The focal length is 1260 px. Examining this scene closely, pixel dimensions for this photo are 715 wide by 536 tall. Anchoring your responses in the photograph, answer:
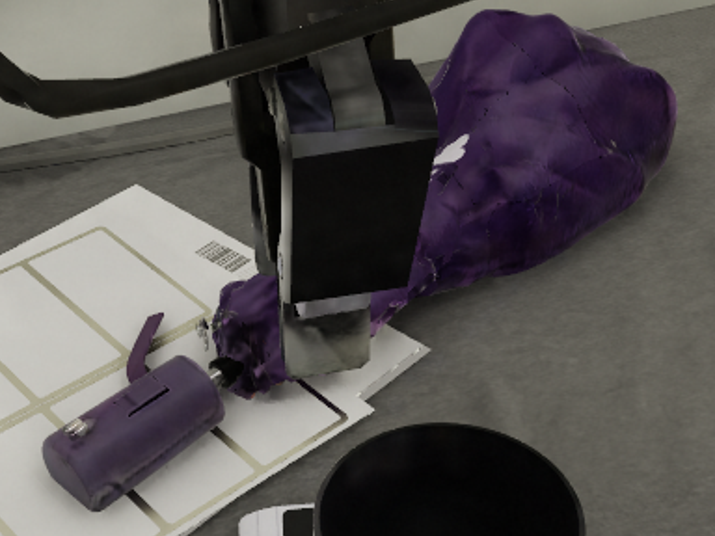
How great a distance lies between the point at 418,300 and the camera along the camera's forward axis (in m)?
0.661

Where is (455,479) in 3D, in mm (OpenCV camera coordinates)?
(33, 71, 425)

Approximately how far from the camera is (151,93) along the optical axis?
16.0 centimetres

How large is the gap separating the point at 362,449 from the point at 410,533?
51 mm

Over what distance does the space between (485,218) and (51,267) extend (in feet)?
0.763

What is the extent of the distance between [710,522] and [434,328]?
6.71 inches

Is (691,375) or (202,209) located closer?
(691,375)

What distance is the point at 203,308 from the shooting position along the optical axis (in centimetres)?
64.8

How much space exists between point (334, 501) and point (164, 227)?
1.111 ft

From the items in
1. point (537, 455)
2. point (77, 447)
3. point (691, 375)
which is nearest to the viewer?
point (537, 455)

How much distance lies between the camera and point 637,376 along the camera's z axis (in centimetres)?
61.3

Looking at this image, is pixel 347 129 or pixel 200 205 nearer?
pixel 347 129

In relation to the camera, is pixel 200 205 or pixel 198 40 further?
pixel 198 40

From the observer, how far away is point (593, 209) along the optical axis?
69.3 centimetres

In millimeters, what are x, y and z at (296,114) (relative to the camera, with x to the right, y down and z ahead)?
(-11, -27, 223)

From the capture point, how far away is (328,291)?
265 mm

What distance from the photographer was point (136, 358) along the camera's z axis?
0.602m

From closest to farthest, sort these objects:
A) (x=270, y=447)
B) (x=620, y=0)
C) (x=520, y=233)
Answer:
(x=270, y=447), (x=520, y=233), (x=620, y=0)

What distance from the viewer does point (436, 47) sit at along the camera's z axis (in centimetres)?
87.3

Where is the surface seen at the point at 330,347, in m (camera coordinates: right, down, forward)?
(-0.007, 0.019, 0.309)

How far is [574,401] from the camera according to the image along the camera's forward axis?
1.968ft

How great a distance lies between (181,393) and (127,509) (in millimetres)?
54

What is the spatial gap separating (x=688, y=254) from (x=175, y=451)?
1.016 ft
